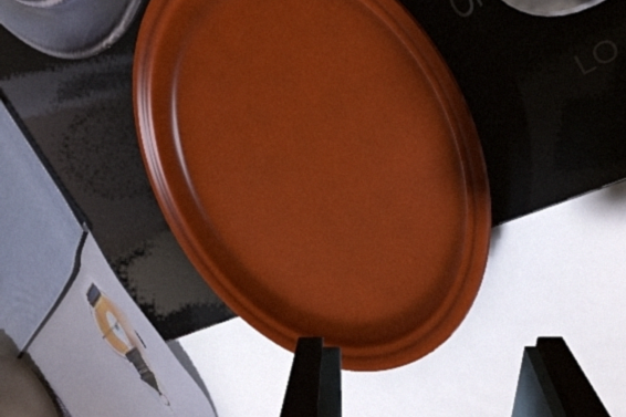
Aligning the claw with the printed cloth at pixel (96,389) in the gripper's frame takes 220 mm left and 259 mm down.
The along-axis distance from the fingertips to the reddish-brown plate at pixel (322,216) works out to 93 mm.
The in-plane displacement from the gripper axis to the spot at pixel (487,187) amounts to 20 mm right and 18 mm up.
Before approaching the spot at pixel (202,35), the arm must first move 66 mm left and 42 mm up.
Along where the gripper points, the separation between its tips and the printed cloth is 241 mm.
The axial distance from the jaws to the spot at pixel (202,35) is 123 mm.
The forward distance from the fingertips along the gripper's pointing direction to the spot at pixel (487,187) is 50 mm.
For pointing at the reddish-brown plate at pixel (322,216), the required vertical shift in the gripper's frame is down.
